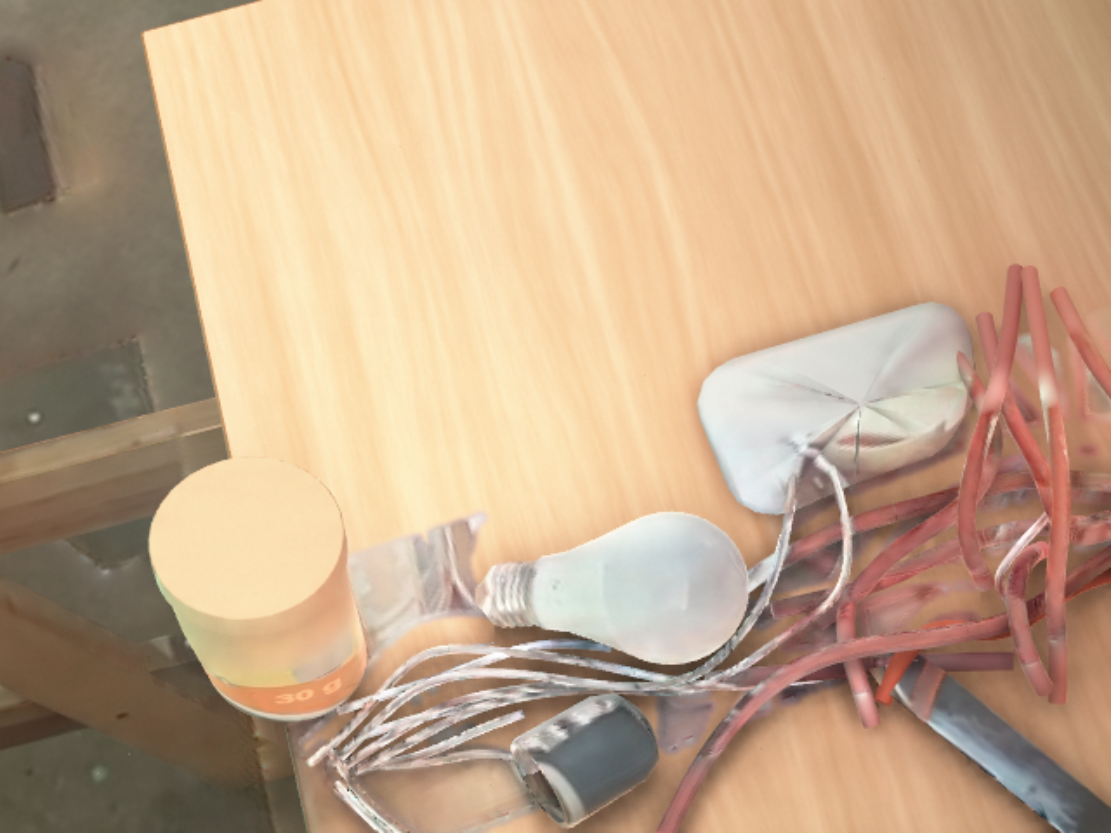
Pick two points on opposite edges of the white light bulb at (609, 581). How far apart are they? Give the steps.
True size ~ 4.8 cm
Endpoints: (595, 538), (634, 655)
Apparent size = sqrt((634 - 595)**2 + (655 - 538)**2) = 123 px
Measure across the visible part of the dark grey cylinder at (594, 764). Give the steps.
True size ~ 3.8 cm
Endpoints: (562, 713), (616, 799)
Apparent size = sqrt((616 - 562)**2 + (799 - 713)**2) = 102 px
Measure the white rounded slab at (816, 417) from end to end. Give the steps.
True size ~ 10.5 cm
Endpoints: (713, 449), (959, 375)
Apparent size = sqrt((959 - 713)**2 + (449 - 375)**2) = 257 px
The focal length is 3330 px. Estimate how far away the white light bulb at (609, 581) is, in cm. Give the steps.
Distance = focal length * true size / apparent size = 3330 * 4.8 / 123 = 130.0 cm
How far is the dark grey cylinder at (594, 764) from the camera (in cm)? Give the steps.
Distance = focal length * true size / apparent size = 3330 * 3.8 / 102 = 124.1 cm
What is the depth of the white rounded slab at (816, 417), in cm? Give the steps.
Distance = focal length * true size / apparent size = 3330 * 10.5 / 257 = 136.1 cm
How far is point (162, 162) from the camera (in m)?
2.386
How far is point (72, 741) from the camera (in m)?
2.139
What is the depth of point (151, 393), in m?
2.280
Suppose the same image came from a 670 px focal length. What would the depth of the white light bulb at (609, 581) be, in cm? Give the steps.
Distance = focal length * true size / apparent size = 670 * 4.8 / 123 = 26.1 cm
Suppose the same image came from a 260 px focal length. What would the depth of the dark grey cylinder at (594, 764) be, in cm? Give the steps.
Distance = focal length * true size / apparent size = 260 * 3.8 / 102 = 9.7 cm
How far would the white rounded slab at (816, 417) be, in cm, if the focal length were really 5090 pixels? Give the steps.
Distance = focal length * true size / apparent size = 5090 * 10.5 / 257 = 208.0 cm
